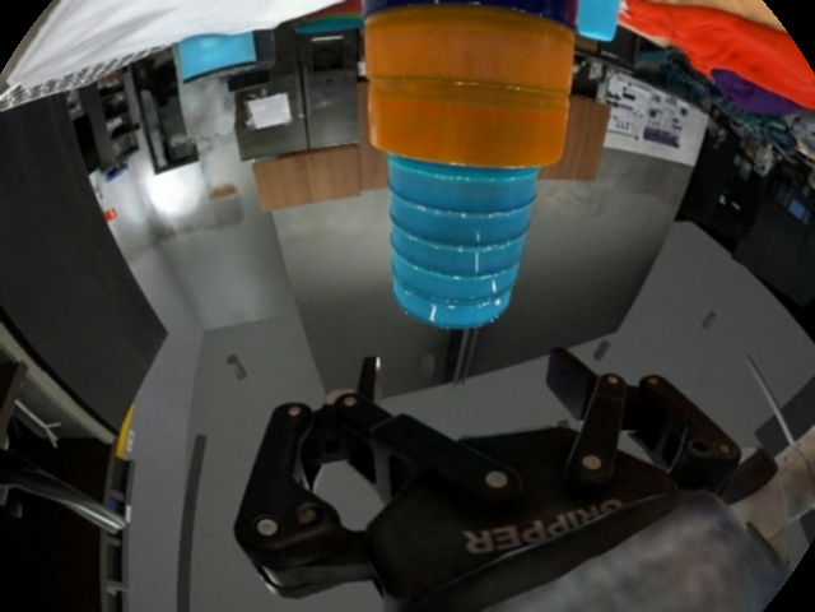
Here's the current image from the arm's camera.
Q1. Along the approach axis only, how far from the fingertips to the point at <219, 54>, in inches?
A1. Something like 5.2 inches.

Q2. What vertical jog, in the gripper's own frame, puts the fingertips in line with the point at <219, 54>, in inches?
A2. In the gripper frame, the vertical correction needed to align with the point at <219, 54> is 10.1 inches up.

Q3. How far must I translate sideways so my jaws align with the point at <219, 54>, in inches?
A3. Just about 8.4 inches to the left.

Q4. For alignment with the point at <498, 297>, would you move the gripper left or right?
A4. Easy: right.

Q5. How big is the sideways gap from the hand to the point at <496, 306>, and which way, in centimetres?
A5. Maybe 1.9 centimetres to the right.

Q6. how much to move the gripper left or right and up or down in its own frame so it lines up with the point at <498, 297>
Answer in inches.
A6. It's 0.7 inches to the right and 1.2 inches up.

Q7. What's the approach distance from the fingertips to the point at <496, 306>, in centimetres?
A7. Approx. 1.0 centimetres.

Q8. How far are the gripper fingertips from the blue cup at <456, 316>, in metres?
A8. approx 0.022 metres

